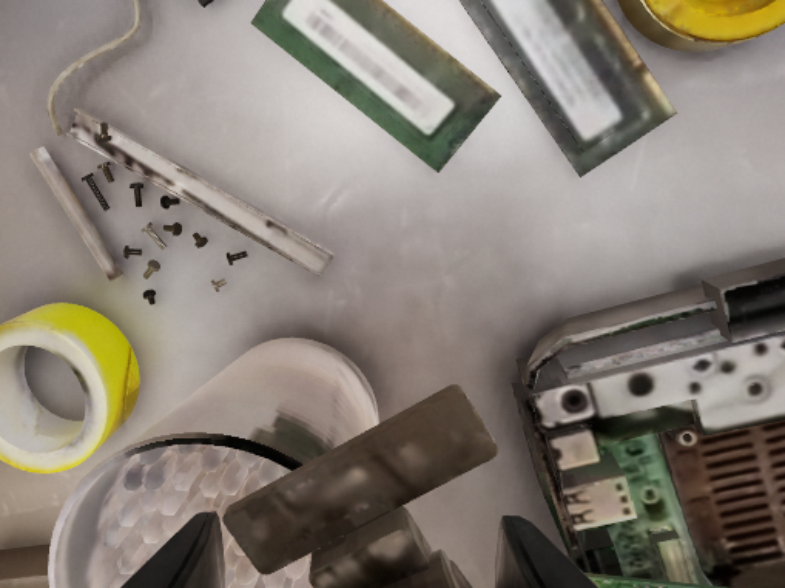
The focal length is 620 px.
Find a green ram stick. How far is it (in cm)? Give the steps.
Position in the image: (352, 65)
Edge pixels: (342, 95), (404, 18)
Size in the image = √((404 - 342)² + (95 - 18)²) = 99 px
Physical size ≈ 2.7 cm
Distance from the camera = focal length × physical size / size in the image = 620 × 2.7 / 99 = 16.9 cm
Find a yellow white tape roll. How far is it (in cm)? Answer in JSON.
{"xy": [2, 392], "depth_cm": 19.9}
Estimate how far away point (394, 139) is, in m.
0.18
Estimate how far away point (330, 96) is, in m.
0.18
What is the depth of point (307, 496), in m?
0.09
